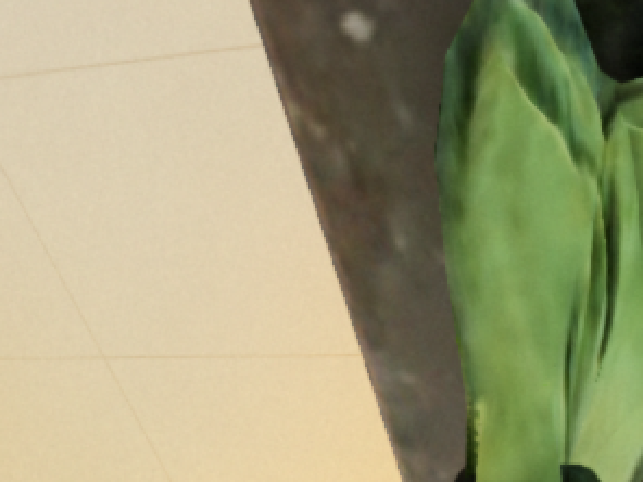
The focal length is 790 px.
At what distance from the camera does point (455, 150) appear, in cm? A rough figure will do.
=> Its depth is about 8 centimetres.
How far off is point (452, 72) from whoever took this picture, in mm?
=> Close to 83 millimetres.
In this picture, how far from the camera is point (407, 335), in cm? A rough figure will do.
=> I'd say 16 centimetres.
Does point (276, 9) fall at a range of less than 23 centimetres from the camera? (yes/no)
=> yes
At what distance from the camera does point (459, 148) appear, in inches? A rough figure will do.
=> Point (459, 148) sits about 3 inches away.
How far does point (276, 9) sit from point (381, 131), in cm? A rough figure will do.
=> Straight line: 3 centimetres.
